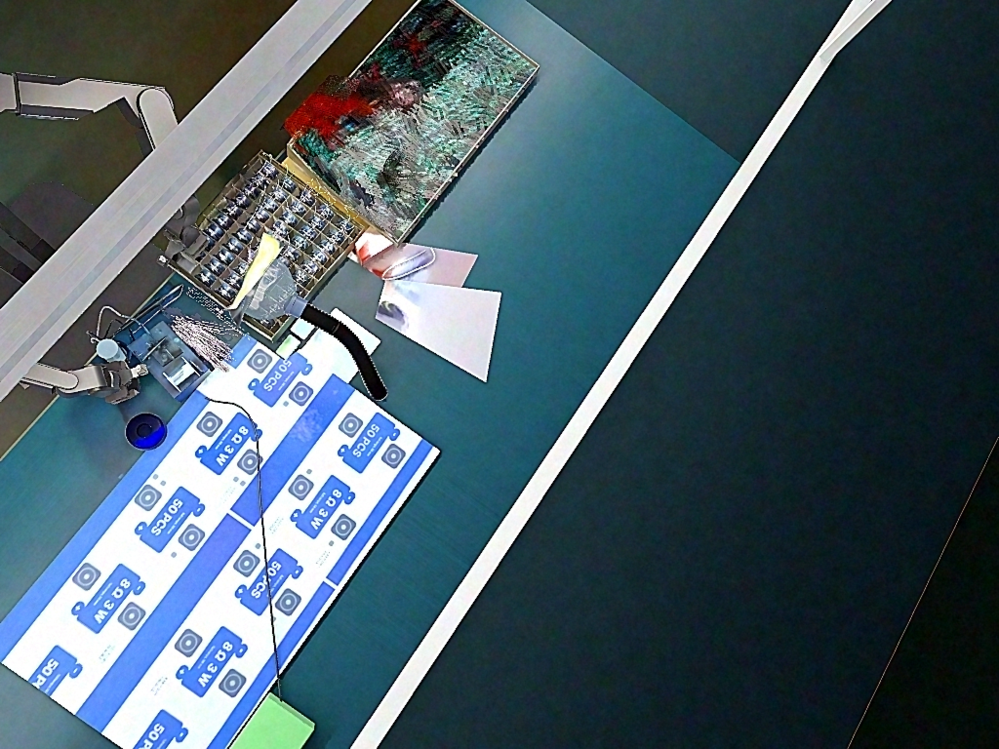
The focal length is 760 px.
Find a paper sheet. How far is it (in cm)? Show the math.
Position in the image: (464, 333)
Edges: (375, 317), (493, 337)
Span in the image = sqrt((493 - 375)^2 + (337 - 317)^2) = 120 px
True span ≈ 37.6 cm
Distance = focal length * true span / span in the image = 760 * 37.6 / 120 = 238.1 cm
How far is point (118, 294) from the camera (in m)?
2.712
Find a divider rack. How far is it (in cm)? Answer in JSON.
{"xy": [185, 263], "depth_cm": 227.9}
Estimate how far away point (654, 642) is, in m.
2.332
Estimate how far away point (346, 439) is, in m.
2.259
